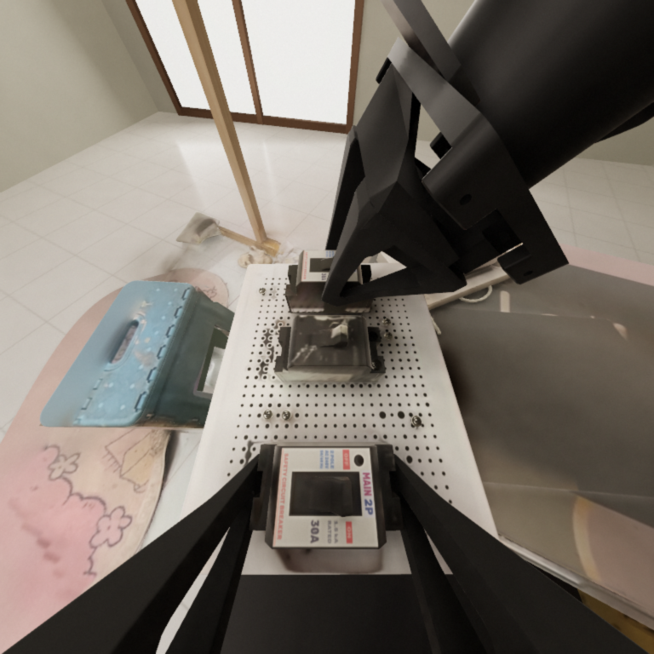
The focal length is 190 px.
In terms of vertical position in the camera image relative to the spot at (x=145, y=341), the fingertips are further down.
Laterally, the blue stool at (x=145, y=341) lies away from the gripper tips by 12 inches to the left.
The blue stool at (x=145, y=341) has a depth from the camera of 13 inches.
